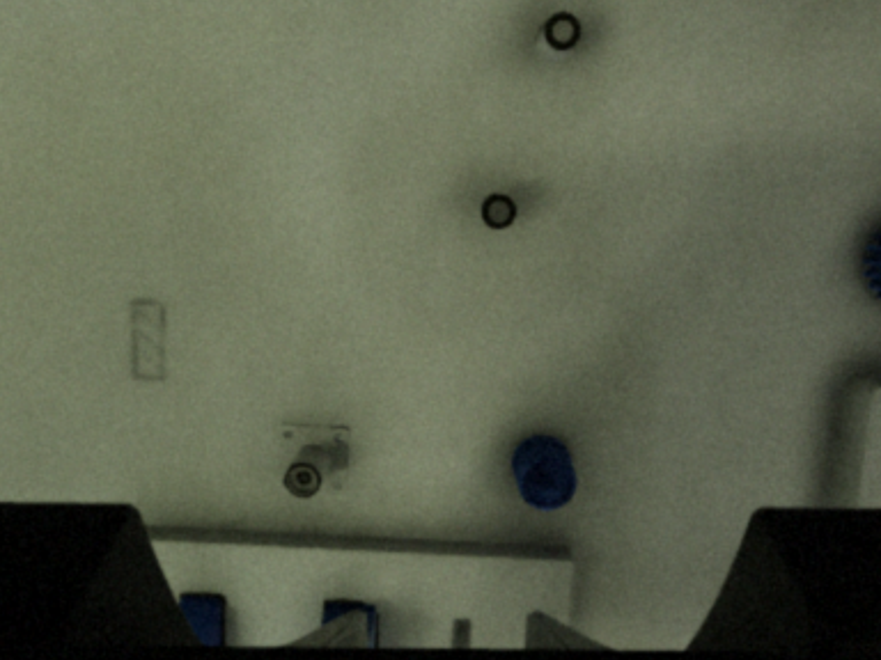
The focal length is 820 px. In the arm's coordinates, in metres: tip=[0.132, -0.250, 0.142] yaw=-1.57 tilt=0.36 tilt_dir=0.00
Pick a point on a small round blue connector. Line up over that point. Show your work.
Small round blue connector: at (547, 473)
Going straight down, the gripper lands at: (448, 518)
Gap right in the image ≈ 0.023 m
Gap up in the image ≈ 0.017 m
Image right, in the arm's axes = (cos(yaw), sin(yaw)) = (cos(-1.57), sin(-1.57)) = (0.001, -1.000)
Image up, in the arm's axes = (-sin(yaw), cos(yaw)) = (1.000, 0.001)
Move = gap right × image right + gap up × image up = 0.023 × (0.001, -1.000) + 0.017 × (1.000, 0.001) = (0.017, -0.023) m
New position = tip + move = (0.132, -0.250) + (0.017, -0.023) = (0.149, -0.273) m
Distance to move = √(0.017² + (-0.023)²) = 0.029 m
Lined up before the move (within 0.02 m)? 0.029 ≥ 0.02, so no
